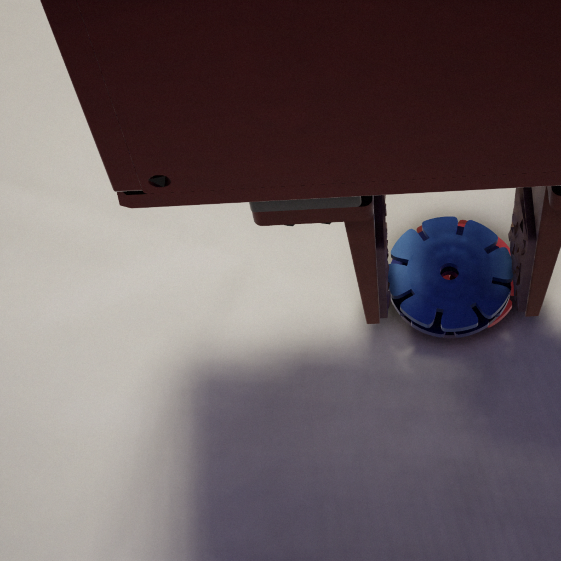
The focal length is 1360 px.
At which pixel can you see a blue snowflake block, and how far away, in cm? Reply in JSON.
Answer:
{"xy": [404, 278], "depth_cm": 35.5}

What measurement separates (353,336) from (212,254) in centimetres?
4.8

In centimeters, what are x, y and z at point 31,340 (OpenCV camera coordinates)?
(-6.9, 1.7, 37.8)

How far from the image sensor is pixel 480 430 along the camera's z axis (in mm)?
354

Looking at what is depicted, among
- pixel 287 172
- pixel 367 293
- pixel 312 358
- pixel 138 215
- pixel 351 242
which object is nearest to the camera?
pixel 287 172

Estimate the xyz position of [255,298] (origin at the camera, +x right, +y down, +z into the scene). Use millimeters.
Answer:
(-7, 5, 377)

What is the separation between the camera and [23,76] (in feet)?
1.377

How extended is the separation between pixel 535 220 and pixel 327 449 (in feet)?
0.276

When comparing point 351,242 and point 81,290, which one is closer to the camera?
point 351,242

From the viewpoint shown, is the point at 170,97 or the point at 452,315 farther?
the point at 452,315

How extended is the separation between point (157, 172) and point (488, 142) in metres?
0.065

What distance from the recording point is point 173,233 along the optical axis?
0.389 meters

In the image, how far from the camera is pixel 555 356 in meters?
0.361

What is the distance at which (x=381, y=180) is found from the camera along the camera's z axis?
10.72 inches

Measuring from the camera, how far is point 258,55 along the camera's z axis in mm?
235

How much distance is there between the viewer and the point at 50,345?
0.377m

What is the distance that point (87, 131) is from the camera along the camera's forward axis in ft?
1.339

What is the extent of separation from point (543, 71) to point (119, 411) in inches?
6.70
